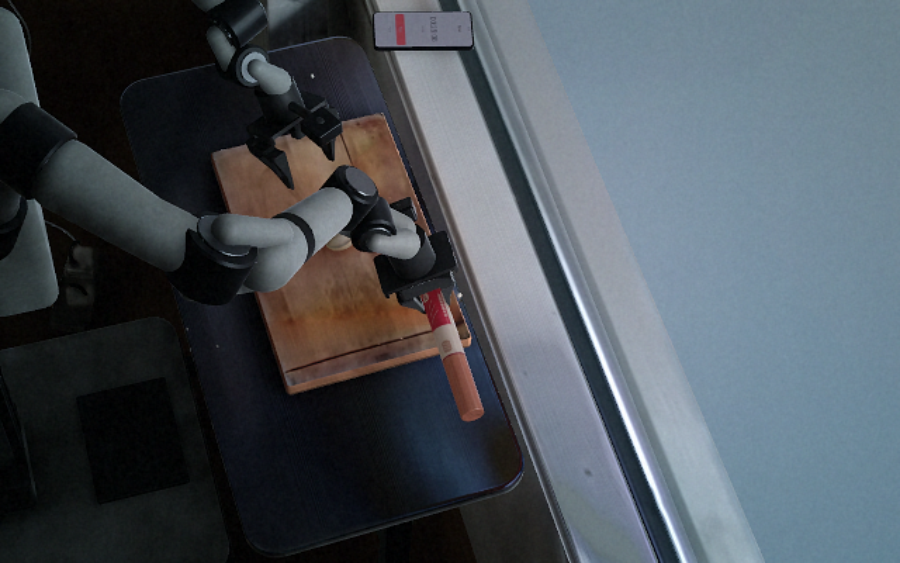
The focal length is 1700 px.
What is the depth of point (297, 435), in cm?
226.3
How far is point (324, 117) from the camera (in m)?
2.26
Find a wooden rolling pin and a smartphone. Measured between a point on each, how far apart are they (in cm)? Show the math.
Wooden rolling pin: at (457, 356), depth ≈ 221.7 cm
Smartphone: at (414, 34), depth ≈ 262.2 cm
Gap in the image plane ≈ 48.2 cm
Depth gap = 262.2 − 221.7 = 40.5 cm
Total distance = √(gap in the image plane² + depth gap²) = √(48.2² + 40.5²) = 63.0 cm
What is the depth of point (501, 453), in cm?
226.6
